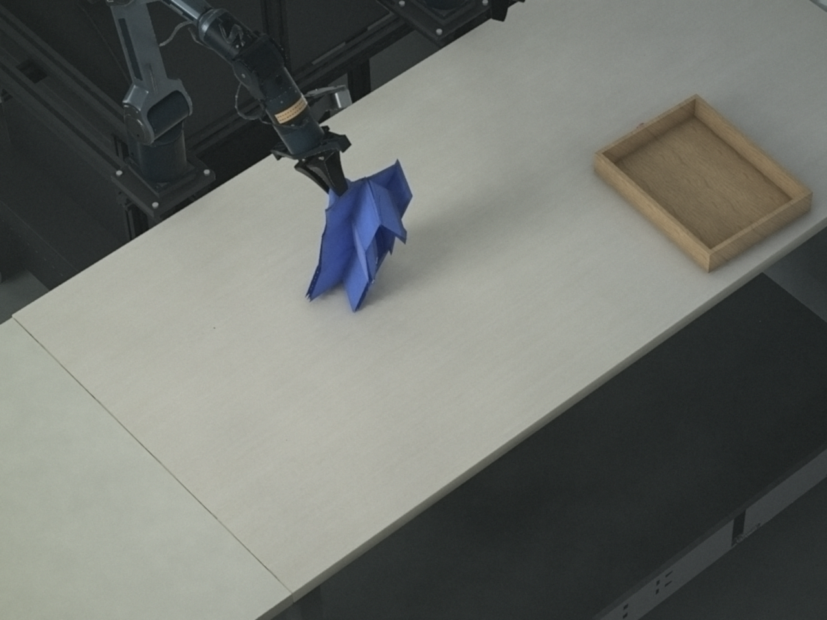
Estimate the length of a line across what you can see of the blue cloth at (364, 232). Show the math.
True span: about 12.2 cm
Opposite edges: (325, 224), (405, 242)
Span in the image = sqrt((405 - 325)^2 + (242 - 224)^2) = 82 px
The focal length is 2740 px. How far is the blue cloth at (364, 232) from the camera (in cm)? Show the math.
Depth = focal length * true span / span in the image = 2740 * 12.2 / 82 = 407.7 cm
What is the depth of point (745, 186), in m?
4.342
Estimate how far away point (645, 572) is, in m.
4.780
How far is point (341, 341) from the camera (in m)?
4.163
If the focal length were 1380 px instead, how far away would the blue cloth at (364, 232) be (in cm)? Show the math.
Depth = focal length * true span / span in the image = 1380 * 12.2 / 82 = 205.3 cm
